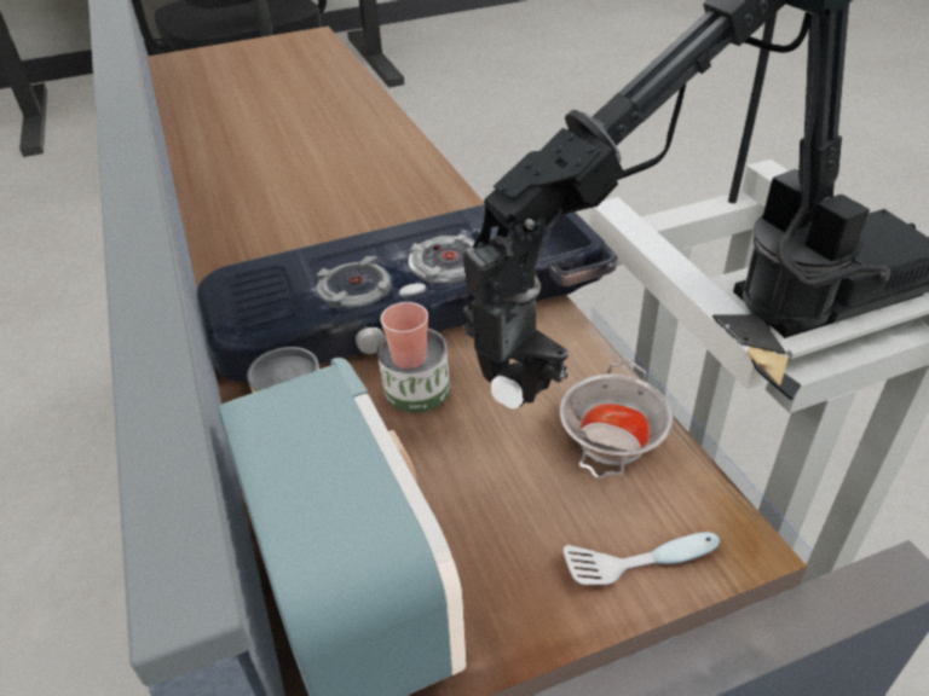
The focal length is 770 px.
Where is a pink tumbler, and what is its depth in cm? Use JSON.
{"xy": [398, 328], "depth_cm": 72.2}
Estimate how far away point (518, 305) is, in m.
0.58
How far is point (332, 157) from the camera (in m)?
1.14
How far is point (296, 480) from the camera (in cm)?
47.5
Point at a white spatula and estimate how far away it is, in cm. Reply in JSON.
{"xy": [688, 546], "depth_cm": 59.7}
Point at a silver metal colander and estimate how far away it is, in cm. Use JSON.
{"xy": [590, 388], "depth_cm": 70.9}
